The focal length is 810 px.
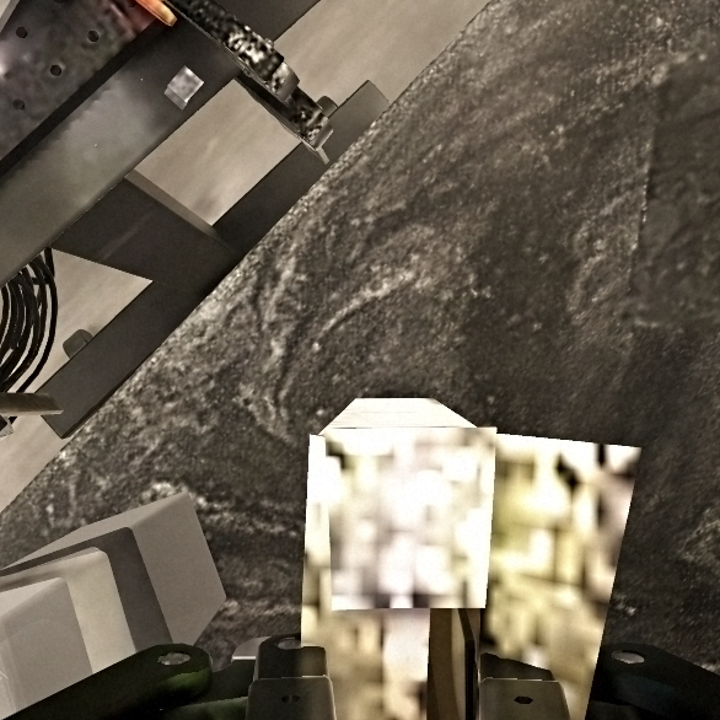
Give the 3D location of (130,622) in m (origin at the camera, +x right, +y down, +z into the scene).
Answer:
(-0.062, 0.071, 0.218)

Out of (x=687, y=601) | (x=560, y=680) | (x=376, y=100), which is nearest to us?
(x=560, y=680)

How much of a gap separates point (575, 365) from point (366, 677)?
19.2 centimetres

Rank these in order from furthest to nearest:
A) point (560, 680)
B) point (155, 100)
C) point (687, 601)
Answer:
point (155, 100) > point (687, 601) > point (560, 680)

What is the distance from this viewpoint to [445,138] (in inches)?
11.98

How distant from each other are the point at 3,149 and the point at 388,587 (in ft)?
1.22

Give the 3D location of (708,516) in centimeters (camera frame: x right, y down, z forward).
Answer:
(13.1, 5.9, 29.9)

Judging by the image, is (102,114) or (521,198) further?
(102,114)

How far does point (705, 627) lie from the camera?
0.982ft

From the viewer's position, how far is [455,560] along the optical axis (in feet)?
0.43

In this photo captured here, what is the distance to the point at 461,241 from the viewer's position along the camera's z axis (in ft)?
1.00

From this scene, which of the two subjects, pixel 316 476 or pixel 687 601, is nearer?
pixel 316 476

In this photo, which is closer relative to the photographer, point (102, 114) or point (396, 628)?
point (396, 628)

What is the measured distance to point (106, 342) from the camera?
109.7 cm

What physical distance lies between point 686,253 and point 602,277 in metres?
0.03

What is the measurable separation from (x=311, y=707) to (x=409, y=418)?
84mm

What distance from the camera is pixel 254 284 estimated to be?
1.010 ft

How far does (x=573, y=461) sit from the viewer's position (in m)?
0.13

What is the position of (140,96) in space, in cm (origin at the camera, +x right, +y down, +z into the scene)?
(-11.3, -13.6, 43.3)

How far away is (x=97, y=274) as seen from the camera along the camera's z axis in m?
1.19

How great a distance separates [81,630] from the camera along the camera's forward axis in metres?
0.19

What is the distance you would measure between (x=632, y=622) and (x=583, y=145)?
0.18 meters

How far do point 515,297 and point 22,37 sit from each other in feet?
0.95
